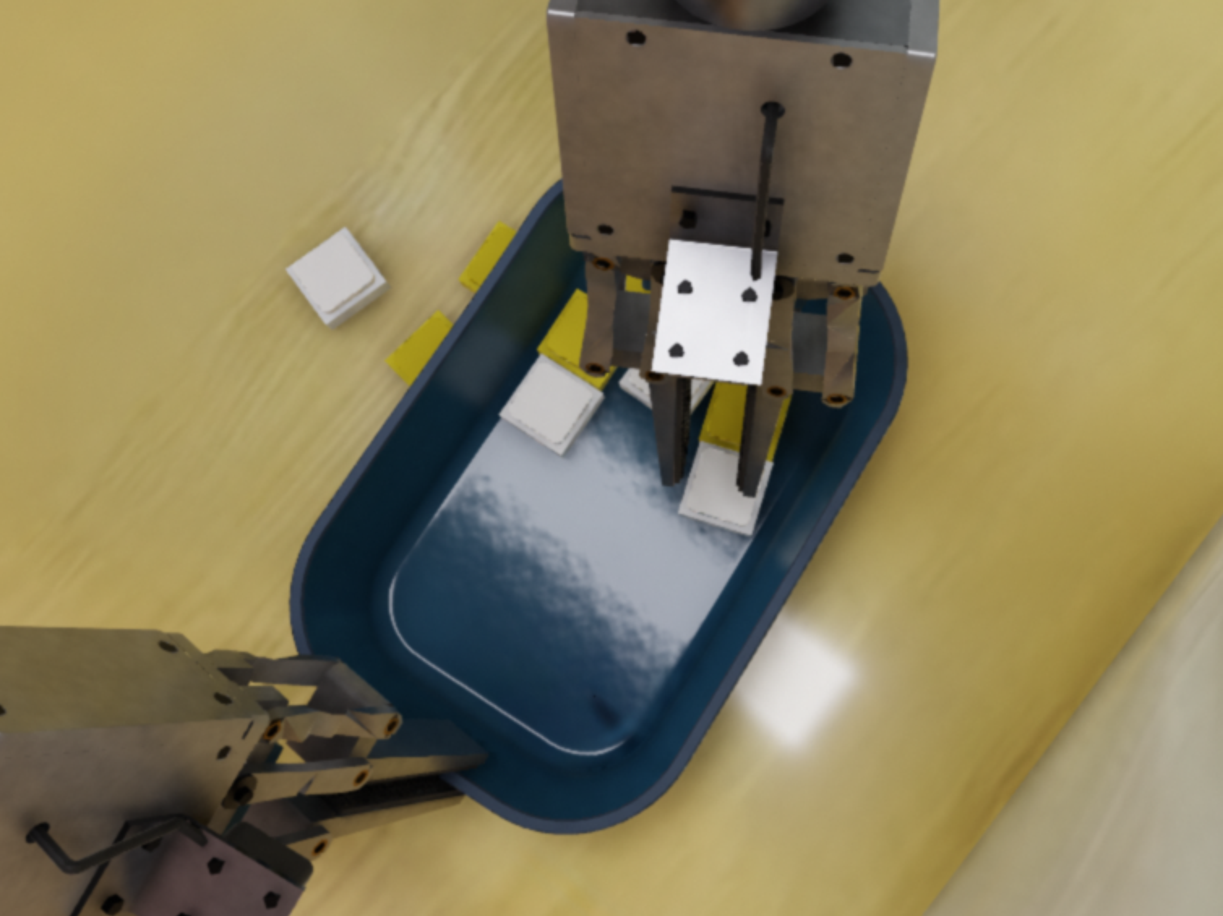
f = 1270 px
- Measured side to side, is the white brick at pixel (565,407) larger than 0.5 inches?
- yes
